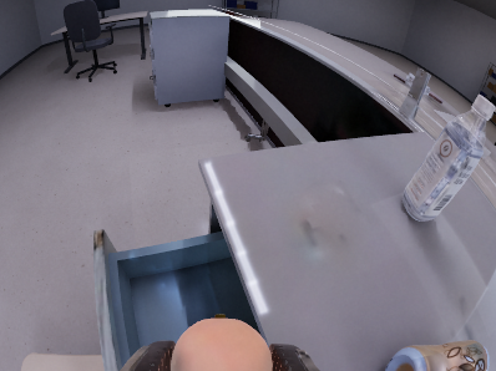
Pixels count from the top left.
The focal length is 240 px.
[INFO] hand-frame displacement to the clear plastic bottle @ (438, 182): 0.281 metres right, 0.104 metres up and 0.097 metres forward
